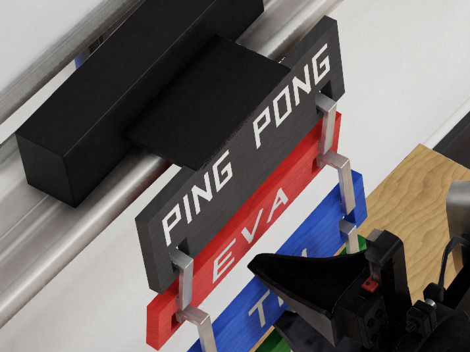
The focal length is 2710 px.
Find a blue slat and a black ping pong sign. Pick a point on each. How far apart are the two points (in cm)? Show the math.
Blue slat: at (220, 341), depth: about 142.0 cm
Black ping pong sign: at (184, 95), depth: about 136.4 cm
Difference across the image: about 12.8 cm
Depth difference = 142.0 - 136.4 = 5.6 cm
Straight-line distance = sqrt(difference across the image^2 + depth difference^2) = sqrt(12.8^2 + 5.6^2) = 14.0 cm
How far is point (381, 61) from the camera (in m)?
2.374
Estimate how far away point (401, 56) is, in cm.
240.1
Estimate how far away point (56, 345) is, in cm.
215.3
